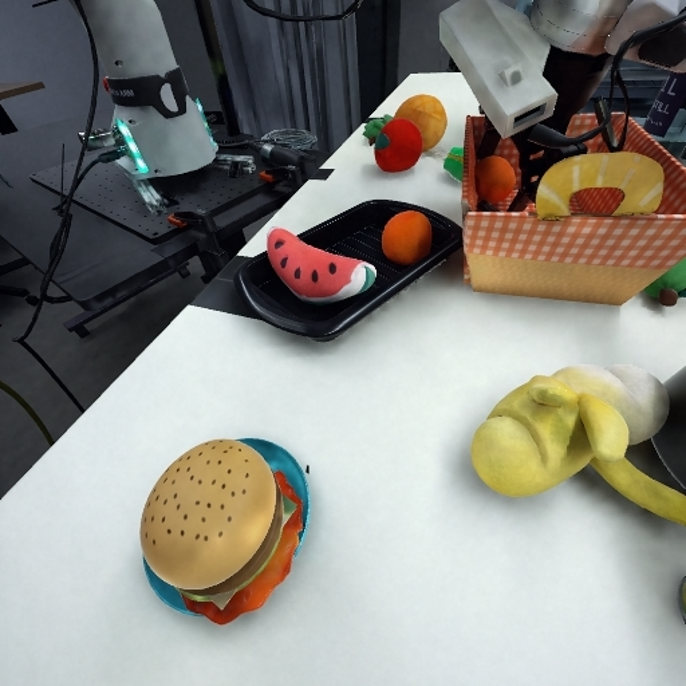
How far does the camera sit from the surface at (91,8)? 46.9 cm, roughly.
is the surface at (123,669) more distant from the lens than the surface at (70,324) no
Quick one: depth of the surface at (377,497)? Depth: 22.0 cm.
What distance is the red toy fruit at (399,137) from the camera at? I'd estimate 53.6 cm.
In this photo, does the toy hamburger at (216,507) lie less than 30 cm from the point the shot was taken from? yes
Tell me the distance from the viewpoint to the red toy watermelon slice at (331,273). Looks like 30.0 cm.
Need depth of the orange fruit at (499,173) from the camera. Its depth is about 41.7 cm.
